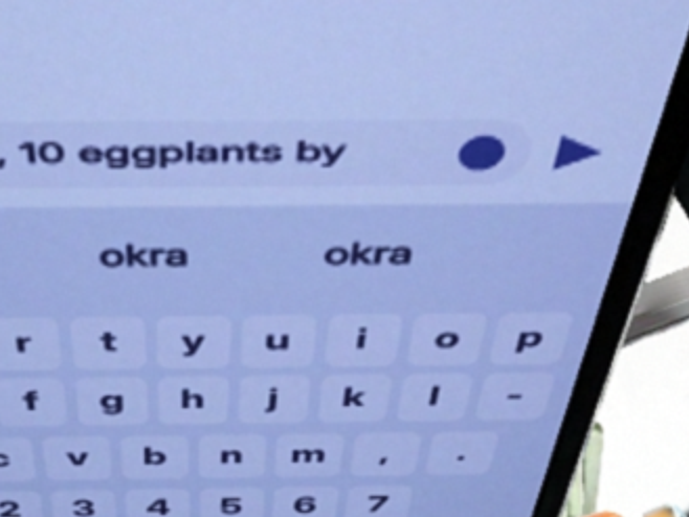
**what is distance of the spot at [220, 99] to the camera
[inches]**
Maybe 3.6 inches.

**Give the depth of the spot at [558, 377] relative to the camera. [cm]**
Maybe 11.4 centimetres.

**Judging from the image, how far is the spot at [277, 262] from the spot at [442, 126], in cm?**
About 1.7 centimetres apart.

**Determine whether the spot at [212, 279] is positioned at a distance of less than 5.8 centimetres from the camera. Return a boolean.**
false

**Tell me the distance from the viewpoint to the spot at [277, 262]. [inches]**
4.0 inches or so.

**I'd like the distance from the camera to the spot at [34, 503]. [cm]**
Around 12.1 centimetres.

